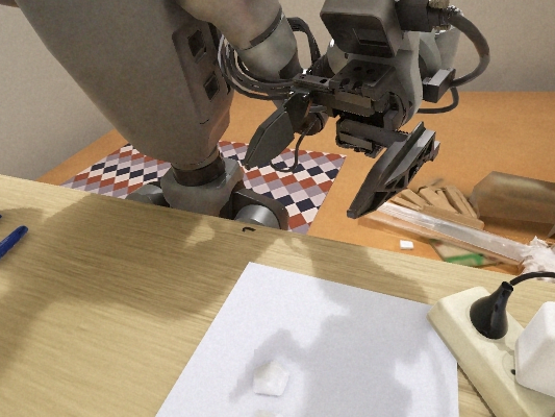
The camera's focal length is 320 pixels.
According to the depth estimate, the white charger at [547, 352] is 20 centimeters from the camera.
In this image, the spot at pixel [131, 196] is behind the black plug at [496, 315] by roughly 38 centimeters.
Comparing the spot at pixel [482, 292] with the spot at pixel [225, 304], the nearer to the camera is the spot at pixel [482, 292].
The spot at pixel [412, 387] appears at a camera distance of 26 centimeters.
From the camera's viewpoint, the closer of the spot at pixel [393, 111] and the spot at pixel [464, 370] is the spot at pixel [393, 111].
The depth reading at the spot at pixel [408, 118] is 24 centimeters.
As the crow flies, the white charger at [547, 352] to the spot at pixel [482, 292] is 9 centimeters.
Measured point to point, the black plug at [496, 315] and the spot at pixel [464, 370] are 5 centimeters apart.
